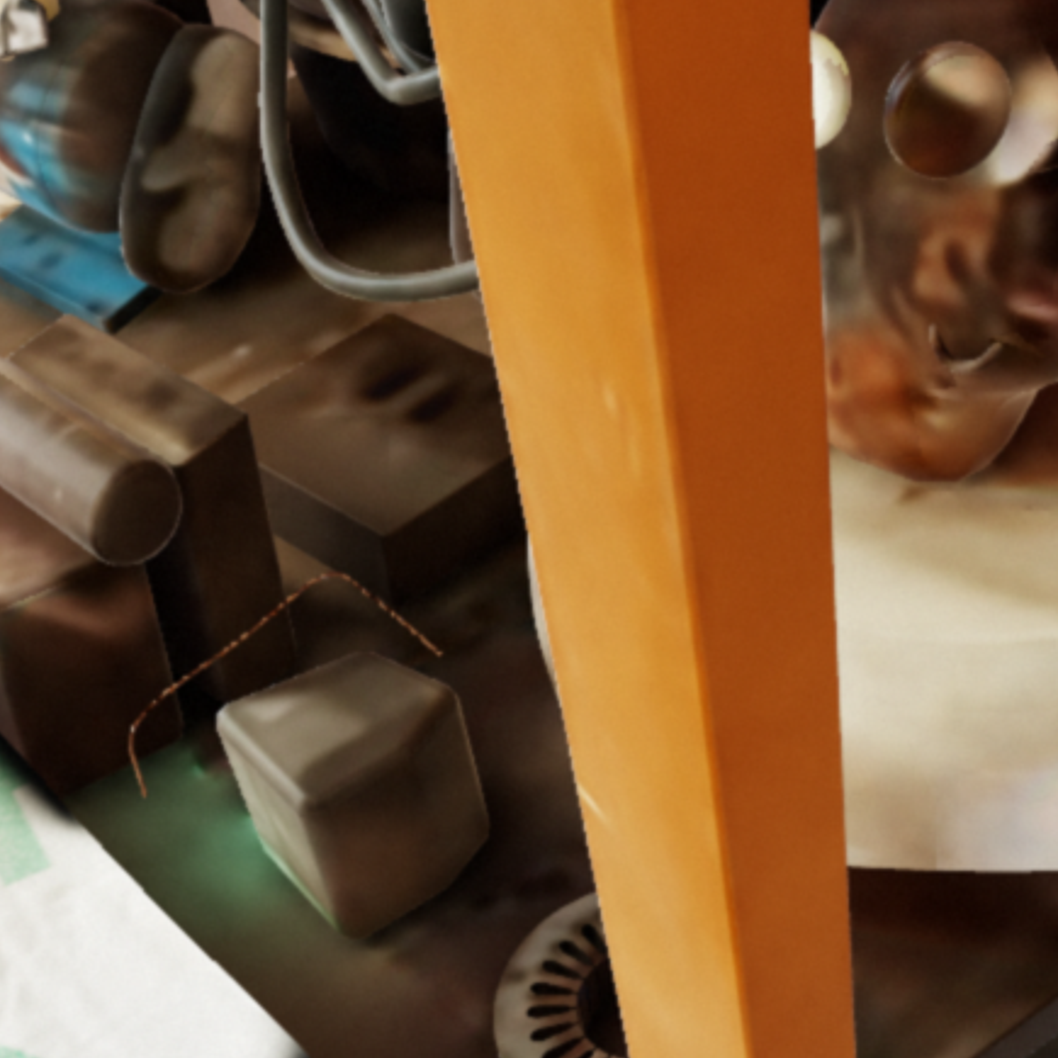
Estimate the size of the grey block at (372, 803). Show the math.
Physical size ≈ 9.2 cm
Edge pixels: (317, 666), (413, 906)
Size in the image = √((413 - 317)² + (906 - 666)²) = 258 px
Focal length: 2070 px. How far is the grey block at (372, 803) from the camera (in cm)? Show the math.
Distance = focal length · physical size / size in the image = 2070 · 9.2 / 258 = 73.8 cm
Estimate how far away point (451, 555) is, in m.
0.859
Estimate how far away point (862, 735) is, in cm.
64.2
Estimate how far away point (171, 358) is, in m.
0.994
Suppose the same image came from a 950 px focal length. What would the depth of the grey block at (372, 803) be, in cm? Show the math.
Distance = focal length · physical size / size in the image = 950 · 9.2 / 258 = 33.9 cm
